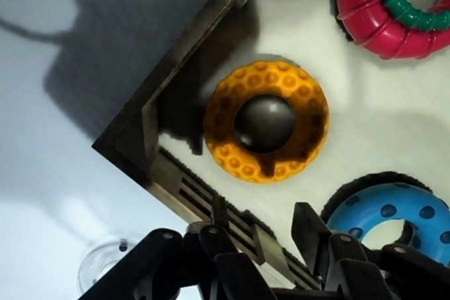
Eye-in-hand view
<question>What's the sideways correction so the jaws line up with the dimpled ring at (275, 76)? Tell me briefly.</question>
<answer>0.6 in right, approximately.</answer>
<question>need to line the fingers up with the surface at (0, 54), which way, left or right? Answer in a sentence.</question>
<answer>I'm going with left.</answer>
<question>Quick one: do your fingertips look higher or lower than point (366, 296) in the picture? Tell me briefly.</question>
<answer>In the picture, the fingertips appear higher than point (366, 296).</answer>
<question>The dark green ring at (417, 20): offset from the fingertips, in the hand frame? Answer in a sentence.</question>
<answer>Go 3.4 in right, 4.1 in up and 1.1 in forward.</answer>
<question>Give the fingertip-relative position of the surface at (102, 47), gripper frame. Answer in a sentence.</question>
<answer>The surface at (102, 47) is 4.1 in left, 3.7 in up and 2.8 in forward.</answer>
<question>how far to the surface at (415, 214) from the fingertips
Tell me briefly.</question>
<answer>About 5.1 in.</answer>
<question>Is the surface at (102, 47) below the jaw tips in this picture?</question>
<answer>No.</answer>
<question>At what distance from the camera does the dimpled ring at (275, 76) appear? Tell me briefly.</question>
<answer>Depth: 7.6 in.</answer>
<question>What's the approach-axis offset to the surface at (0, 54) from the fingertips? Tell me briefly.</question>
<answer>About 2.8 in, forward only.</answer>
